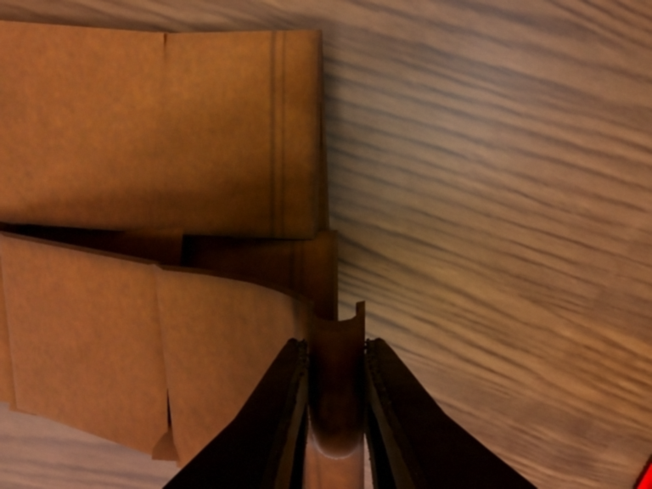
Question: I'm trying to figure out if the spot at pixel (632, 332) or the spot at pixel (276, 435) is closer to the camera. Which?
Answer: The spot at pixel (276, 435)

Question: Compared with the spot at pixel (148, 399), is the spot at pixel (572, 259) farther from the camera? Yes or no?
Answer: Yes

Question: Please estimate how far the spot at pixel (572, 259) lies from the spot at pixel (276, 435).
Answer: ~19.8 cm

